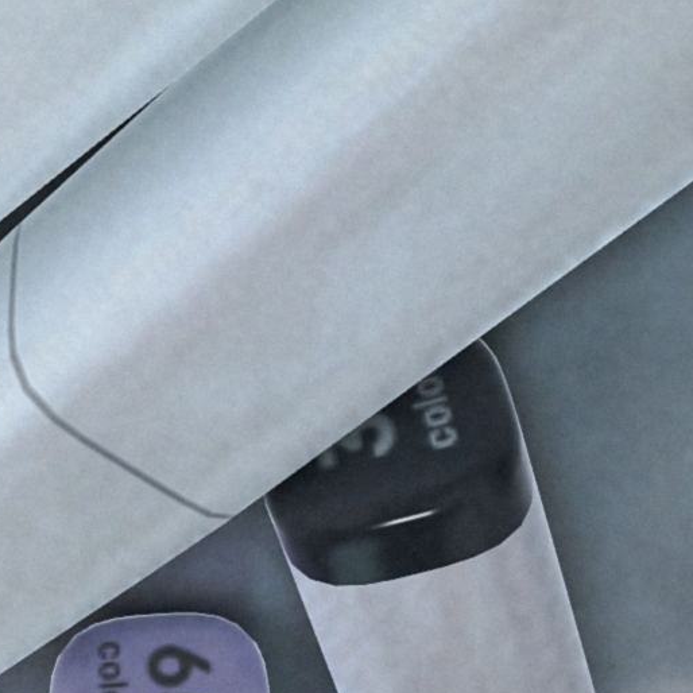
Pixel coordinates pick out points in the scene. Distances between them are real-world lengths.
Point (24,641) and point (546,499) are 34 mm apart.
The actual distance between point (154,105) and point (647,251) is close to 29 mm.
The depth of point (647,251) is 81 mm.
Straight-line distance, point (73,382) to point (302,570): 18 mm.
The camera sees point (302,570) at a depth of 75 mm.
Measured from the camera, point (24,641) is 73 mm away.
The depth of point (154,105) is 67 mm.
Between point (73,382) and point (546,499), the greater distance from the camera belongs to point (546,499).
